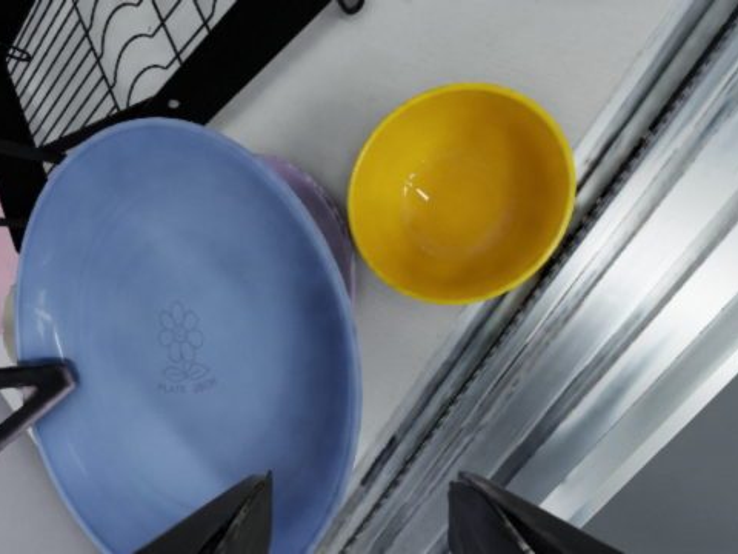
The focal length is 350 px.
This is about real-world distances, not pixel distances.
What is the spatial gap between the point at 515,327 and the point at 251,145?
25.0cm

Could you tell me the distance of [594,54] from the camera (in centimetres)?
20.6

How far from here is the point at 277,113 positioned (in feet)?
0.921

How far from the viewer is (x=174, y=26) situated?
1.030 ft

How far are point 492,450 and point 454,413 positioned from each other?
1.20 inches

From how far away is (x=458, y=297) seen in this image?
185mm

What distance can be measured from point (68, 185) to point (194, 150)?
76mm

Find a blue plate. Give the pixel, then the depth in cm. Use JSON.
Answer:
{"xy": [245, 327], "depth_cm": 14.9}

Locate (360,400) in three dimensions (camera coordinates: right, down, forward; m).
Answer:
(-0.003, 0.038, 0.106)

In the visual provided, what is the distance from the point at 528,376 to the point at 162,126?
0.228m

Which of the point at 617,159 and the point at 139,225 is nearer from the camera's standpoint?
the point at 139,225

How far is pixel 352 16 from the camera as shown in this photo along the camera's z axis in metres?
0.252

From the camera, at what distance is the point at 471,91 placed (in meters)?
0.177

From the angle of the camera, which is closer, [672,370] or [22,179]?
[672,370]

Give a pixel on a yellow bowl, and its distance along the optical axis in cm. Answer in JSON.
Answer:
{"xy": [449, 233], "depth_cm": 23.4}

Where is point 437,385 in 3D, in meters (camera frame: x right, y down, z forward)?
(0.051, 0.085, 0.278)

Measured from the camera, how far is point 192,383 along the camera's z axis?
0.161m

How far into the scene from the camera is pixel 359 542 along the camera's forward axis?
0.873ft
